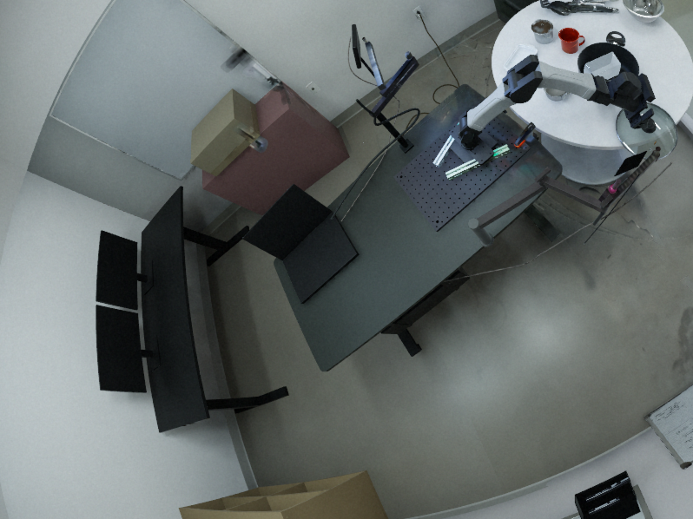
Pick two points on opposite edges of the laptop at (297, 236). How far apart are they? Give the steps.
Real size ≈ 38.3 cm
Edges: (271, 207), (334, 276)
Apparent size = √((334 − 271)² + (276 − 207)²) = 93 px
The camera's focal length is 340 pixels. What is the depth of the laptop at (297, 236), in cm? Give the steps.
Distance from the camera = focal length × real size ÷ apparent size = 340 × 38.3 ÷ 93 = 140.0 cm
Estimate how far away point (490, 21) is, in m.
2.335
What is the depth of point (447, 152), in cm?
128.5
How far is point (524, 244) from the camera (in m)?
1.783
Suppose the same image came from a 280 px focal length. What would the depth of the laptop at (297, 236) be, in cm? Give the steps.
Distance from the camera = focal length × real size ÷ apparent size = 280 × 38.3 ÷ 93 = 115.3 cm
